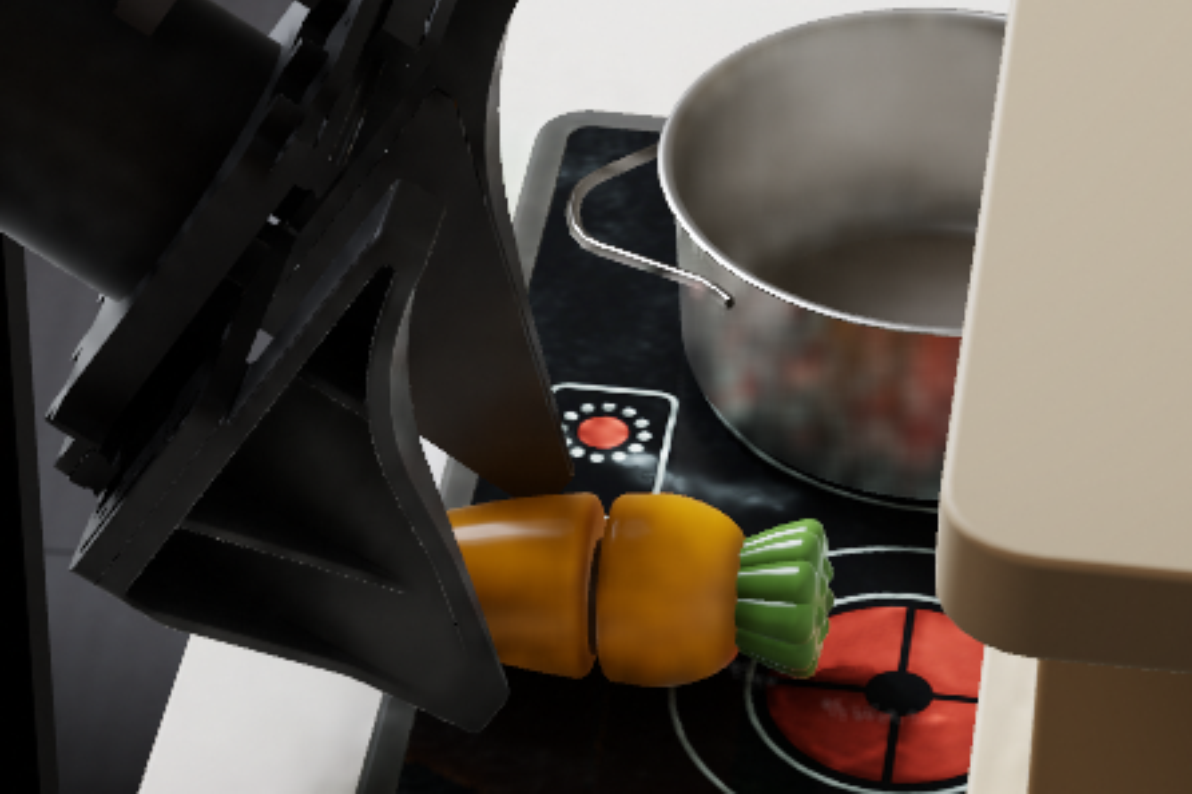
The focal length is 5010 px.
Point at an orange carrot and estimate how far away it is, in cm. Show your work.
Position in the image: (661, 594)
Opposite edges: (636, 684), (641, 495)
Span in pixels = √((641 - 636)² + (684 - 495)²) = 189 px
Actual span ≈ 3.7 cm
Distance = focal length · actual span / span in pixels = 5010 · 3.7 / 189 = 98.1 cm
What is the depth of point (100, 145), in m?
0.90
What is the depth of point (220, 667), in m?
1.00
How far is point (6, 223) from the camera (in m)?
0.92
